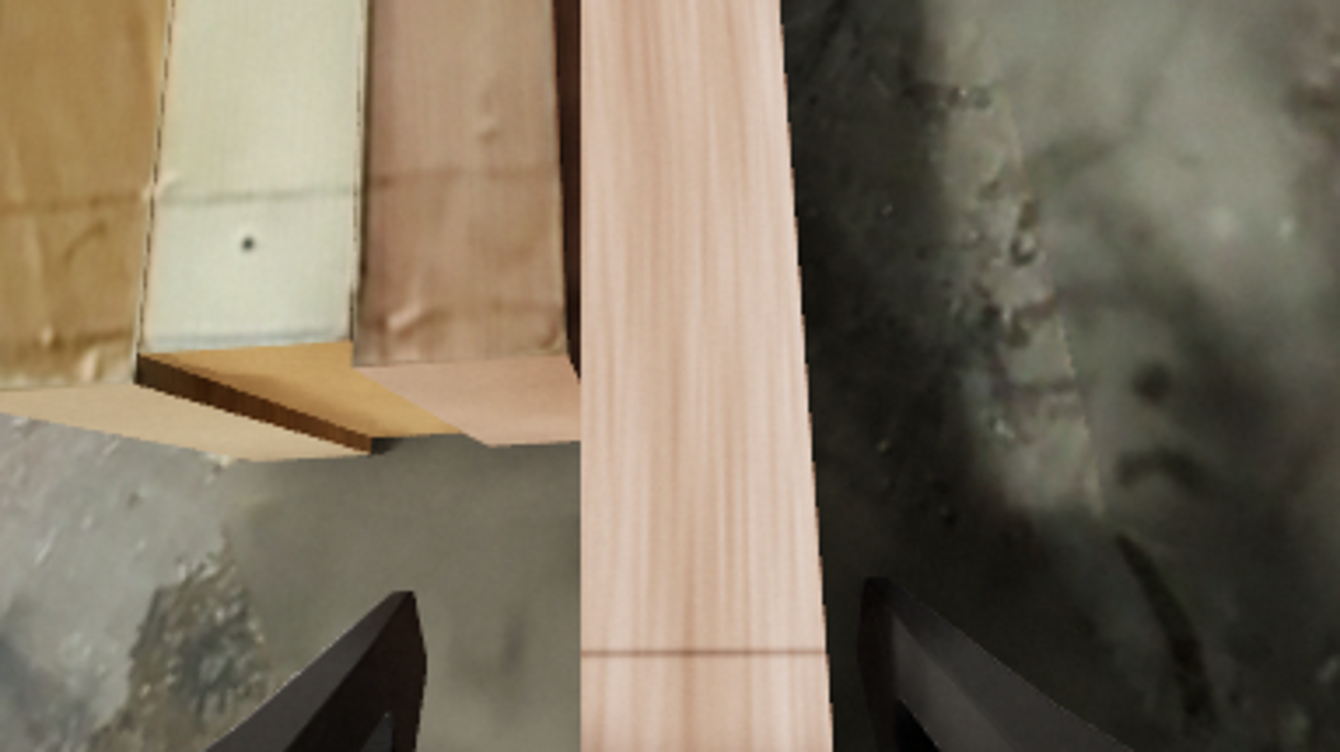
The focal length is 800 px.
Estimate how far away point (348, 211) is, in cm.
9.3
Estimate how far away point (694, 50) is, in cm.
9.6
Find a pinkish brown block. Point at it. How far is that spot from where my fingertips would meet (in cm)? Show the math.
Where the fingertips would meet: at (639, 623), depth ≈ 10.8 cm
Pinkish brown block: at (697, 180), depth ≈ 9.2 cm
Forward = object depth − fingertip depth = 9.2 − 10.8 = -1.6 cm
Right of the fingertips ≈ 0.6 cm
Down from the fingertips ≈ -5.7 cm
Total distance = √(forward² + right² + down²) = √((-1.6)² + 0.6² + (-5.7)²) = 6.0 cm
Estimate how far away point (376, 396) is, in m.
0.123
